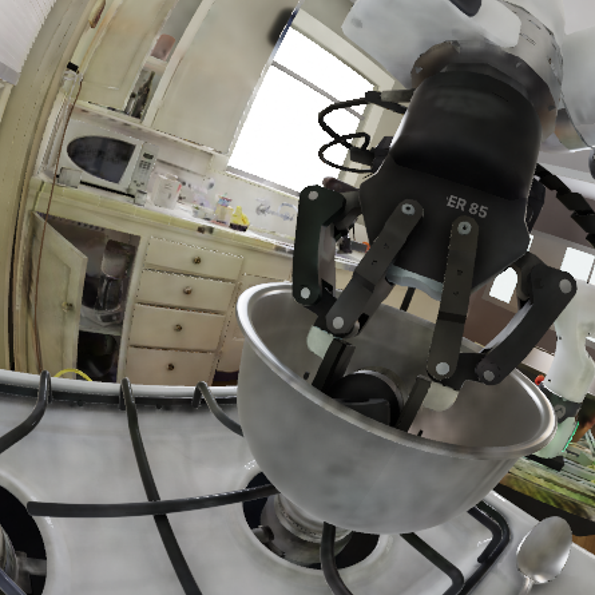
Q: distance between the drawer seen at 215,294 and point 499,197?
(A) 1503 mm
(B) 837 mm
(A) 1503 mm

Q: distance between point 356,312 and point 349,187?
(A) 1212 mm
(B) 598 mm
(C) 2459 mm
(B) 598 mm

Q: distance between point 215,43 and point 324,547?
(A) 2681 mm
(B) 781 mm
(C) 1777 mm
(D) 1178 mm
(C) 1777 mm

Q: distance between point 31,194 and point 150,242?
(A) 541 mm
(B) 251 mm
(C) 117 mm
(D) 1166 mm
(A) 541 mm

